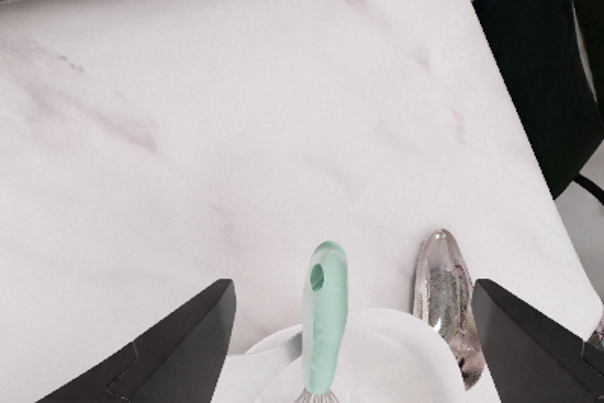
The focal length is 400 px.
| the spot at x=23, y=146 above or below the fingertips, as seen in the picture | above |
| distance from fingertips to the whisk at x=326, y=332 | 8.2 centimeters |
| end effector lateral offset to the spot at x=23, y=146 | 21.5 centimeters to the left |
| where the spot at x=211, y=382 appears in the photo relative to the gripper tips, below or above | below |
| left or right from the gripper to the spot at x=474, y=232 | right |
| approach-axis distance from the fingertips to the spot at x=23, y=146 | 16.4 centimeters |
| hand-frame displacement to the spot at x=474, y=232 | 16.6 centimeters to the right, 17.0 centimeters down and 35.4 centimeters forward |
